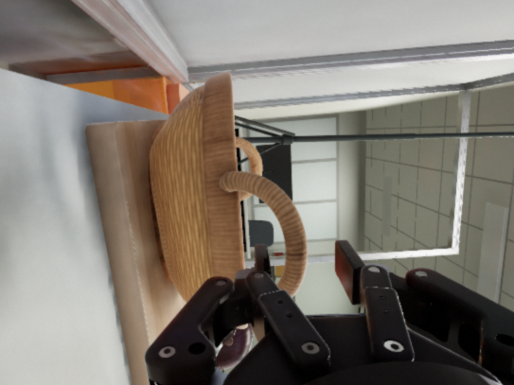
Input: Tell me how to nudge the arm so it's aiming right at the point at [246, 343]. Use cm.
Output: You point straight at the point at [246, 343] after moving 2.8 cm left and 21.3 cm down.
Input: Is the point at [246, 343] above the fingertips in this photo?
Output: No.
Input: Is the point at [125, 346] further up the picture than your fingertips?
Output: No.
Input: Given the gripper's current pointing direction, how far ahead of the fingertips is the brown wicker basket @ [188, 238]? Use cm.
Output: Looking down the gripper's axis, the fingertips are behind the brown wicker basket @ [188, 238] by 4.4 cm.
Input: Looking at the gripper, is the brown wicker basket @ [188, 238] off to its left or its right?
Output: Compared with the jaws, the brown wicker basket @ [188, 238] is off to the left.
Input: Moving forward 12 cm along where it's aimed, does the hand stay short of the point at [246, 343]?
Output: yes
